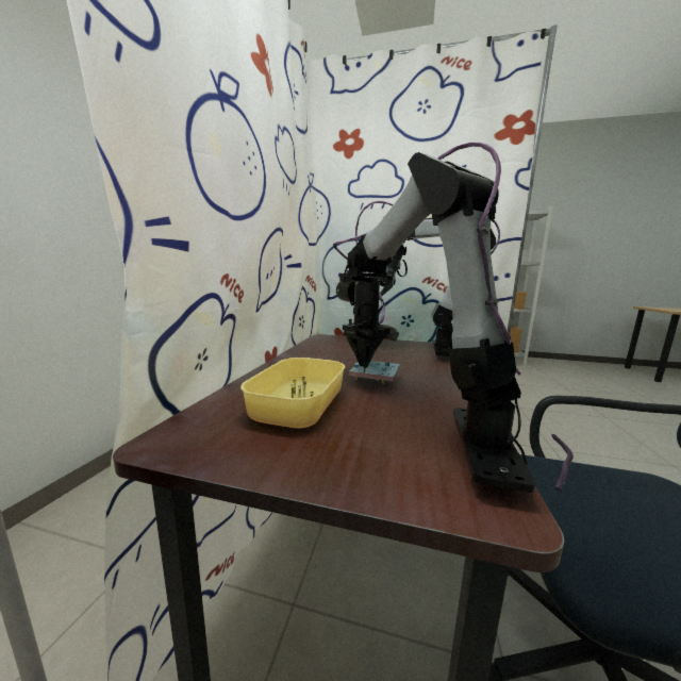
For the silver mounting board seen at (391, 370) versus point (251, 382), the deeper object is the silver mounting board seen at (391, 370).
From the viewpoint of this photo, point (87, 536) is 1.119 m away.
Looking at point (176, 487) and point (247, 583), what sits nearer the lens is point (176, 487).
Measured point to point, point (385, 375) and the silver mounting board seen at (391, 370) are 0.035 m apart.
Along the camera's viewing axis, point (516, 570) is 0.939 m out.
